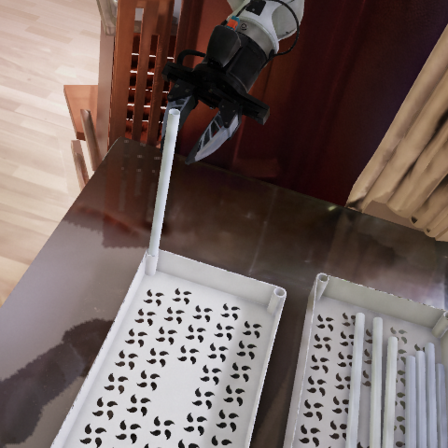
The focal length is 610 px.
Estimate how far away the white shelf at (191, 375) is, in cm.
75.6
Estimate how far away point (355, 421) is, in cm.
74.7
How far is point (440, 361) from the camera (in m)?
0.85
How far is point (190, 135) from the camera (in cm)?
109.7
